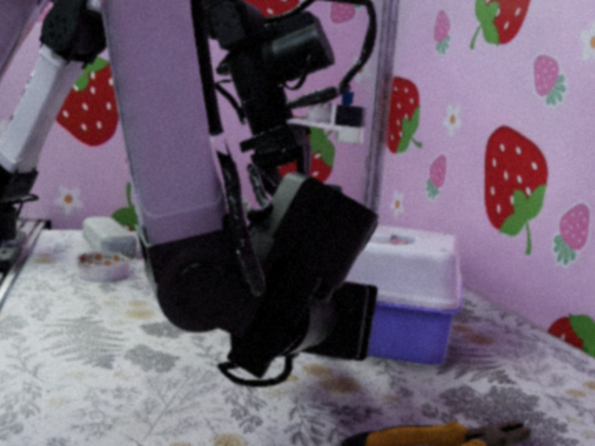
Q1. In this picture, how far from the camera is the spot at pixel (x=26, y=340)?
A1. Approximately 617 mm.

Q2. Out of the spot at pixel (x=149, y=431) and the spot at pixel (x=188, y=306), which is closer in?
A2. The spot at pixel (x=188, y=306).

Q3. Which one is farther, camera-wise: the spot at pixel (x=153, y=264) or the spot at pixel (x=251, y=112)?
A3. The spot at pixel (x=251, y=112).

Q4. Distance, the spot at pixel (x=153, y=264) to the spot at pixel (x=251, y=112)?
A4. Approximately 396 mm.

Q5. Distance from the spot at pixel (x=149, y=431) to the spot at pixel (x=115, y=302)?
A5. Approximately 339 mm.

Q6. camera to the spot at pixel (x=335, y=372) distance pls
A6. Approximately 620 mm.

